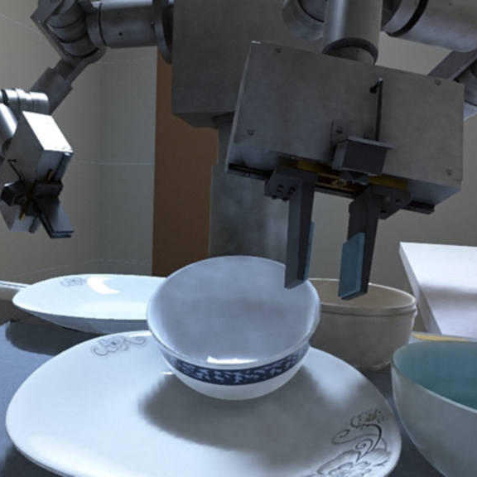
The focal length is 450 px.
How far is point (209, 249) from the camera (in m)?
0.86
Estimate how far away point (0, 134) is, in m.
0.66
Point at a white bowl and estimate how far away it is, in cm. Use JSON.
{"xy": [206, 339], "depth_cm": 35.4}
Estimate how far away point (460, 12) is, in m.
0.42
